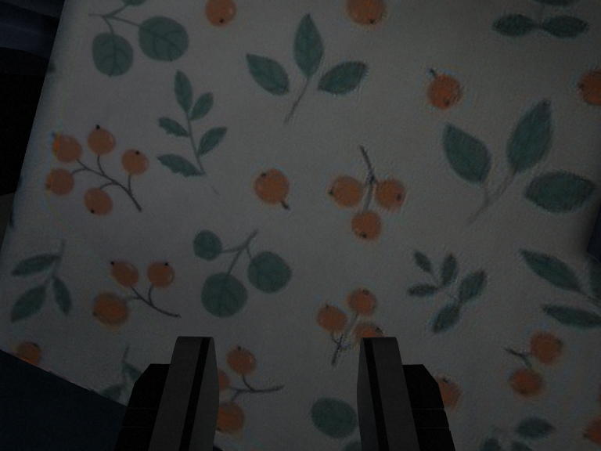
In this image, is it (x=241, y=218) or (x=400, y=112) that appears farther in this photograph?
(x=241, y=218)

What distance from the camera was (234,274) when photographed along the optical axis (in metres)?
0.463

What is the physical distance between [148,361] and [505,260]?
0.280 m

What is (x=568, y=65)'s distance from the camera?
16.07 inches

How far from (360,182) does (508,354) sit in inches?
6.50

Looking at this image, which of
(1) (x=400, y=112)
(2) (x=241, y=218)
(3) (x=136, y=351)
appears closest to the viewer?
(1) (x=400, y=112)

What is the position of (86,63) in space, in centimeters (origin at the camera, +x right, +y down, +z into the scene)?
(-15.3, -11.6, 44.3)

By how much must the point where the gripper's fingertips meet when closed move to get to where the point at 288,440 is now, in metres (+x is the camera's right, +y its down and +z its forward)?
(-0.007, 0.135, 0.360)

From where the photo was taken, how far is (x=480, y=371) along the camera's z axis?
455 millimetres

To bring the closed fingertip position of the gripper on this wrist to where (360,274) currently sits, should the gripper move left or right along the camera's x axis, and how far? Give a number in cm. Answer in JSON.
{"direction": "right", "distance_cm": 4.6}

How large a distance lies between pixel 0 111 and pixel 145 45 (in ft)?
0.954

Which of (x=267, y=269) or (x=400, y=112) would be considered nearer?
(x=400, y=112)

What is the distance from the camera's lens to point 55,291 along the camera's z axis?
481mm

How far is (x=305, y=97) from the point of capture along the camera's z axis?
16.96 inches

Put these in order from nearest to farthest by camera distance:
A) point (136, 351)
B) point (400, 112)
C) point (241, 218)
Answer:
point (400, 112), point (241, 218), point (136, 351)

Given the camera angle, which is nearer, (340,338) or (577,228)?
(577,228)

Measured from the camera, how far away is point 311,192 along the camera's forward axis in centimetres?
44.4

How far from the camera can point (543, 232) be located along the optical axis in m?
0.431

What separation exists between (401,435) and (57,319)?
0.437m

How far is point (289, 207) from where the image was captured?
449mm

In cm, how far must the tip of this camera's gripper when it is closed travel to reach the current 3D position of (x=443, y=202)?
33.0

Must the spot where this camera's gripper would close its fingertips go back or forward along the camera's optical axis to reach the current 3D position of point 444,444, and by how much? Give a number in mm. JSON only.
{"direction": "back", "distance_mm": 18}

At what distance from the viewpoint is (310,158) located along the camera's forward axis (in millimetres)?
439

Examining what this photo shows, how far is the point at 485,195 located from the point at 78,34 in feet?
1.010

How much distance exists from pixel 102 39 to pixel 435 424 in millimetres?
403

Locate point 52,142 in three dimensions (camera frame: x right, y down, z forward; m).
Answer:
(-0.183, -0.061, 0.457)

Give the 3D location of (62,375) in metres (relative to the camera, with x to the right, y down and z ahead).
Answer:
(-0.190, 0.120, 0.495)
